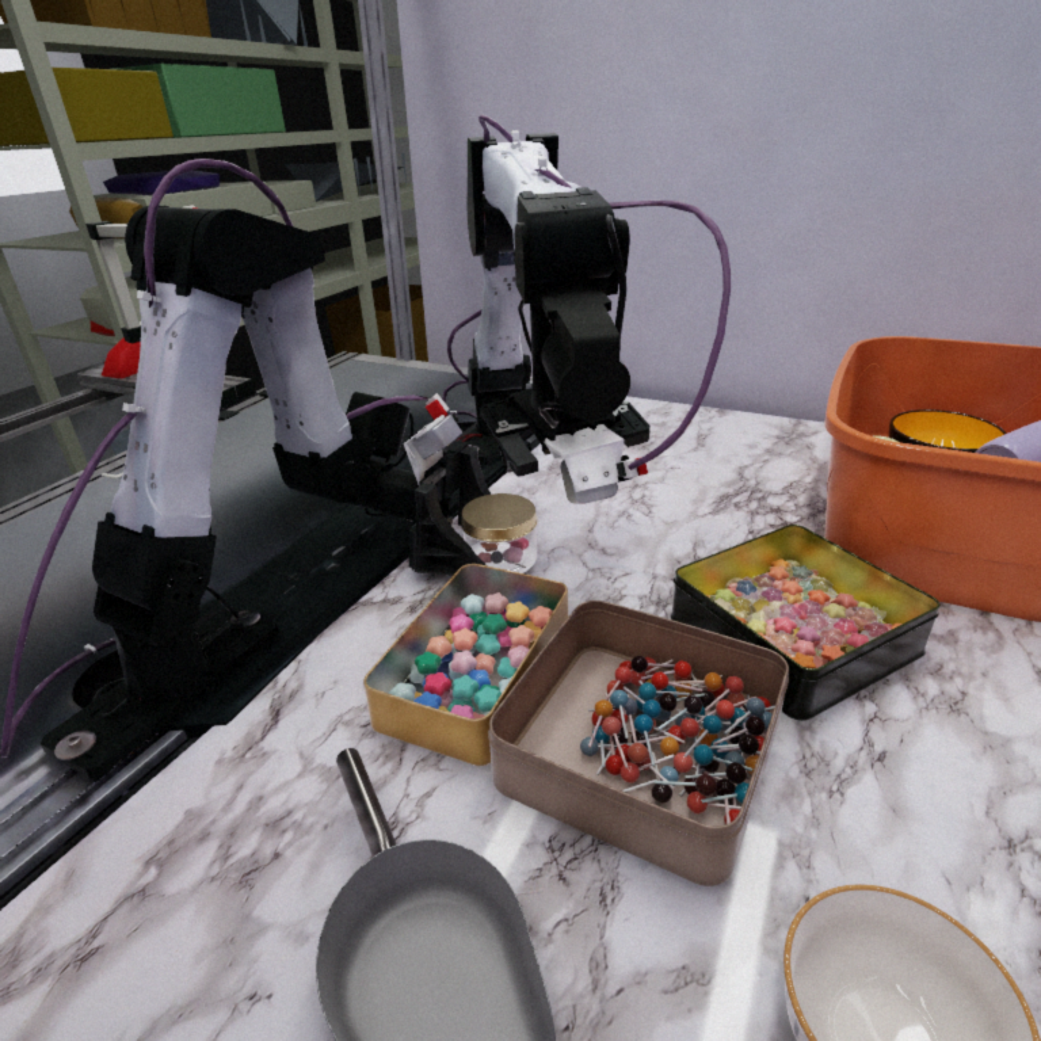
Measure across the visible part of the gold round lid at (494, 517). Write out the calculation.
Real size: about 8.0 cm
Opposite edges: (462, 517), (536, 517)
Apparent size = 536 - 462 = 74 px
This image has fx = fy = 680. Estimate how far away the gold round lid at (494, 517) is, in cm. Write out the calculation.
Depth = focal length * real size / apparent size = 680 * 8.0 / 74 = 73.5 cm
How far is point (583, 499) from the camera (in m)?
0.583
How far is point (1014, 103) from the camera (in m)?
0.845
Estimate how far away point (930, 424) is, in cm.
87.4
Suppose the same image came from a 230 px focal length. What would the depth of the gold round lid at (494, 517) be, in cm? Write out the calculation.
Depth = focal length * real size / apparent size = 230 * 8.0 / 74 = 24.9 cm
